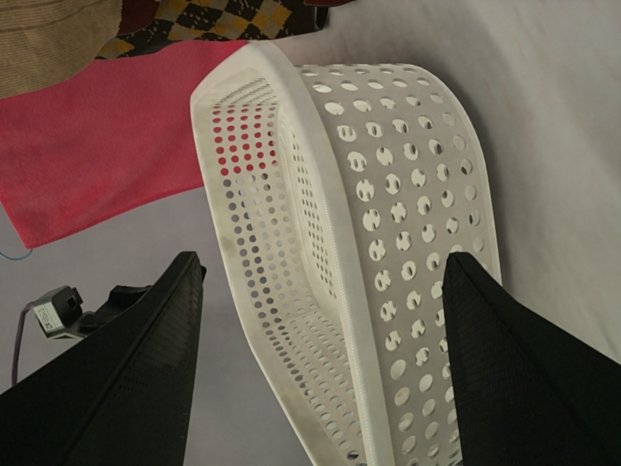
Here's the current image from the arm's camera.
From the camera, how far is the spot at (403, 339)? Answer in a sentence.
I'd say 7.6 inches.

From the camera, how far is the white perforated basket at (266, 82)? Answer in a sentence.
I'd say 11.3 inches.

From the camera, how far is the spot at (227, 88)? Answer in a sentence.
I'd say 12.3 inches.

From the camera, how far is the spot at (76, 234)? Answer in a sentence.
I'd say 31.9 inches.

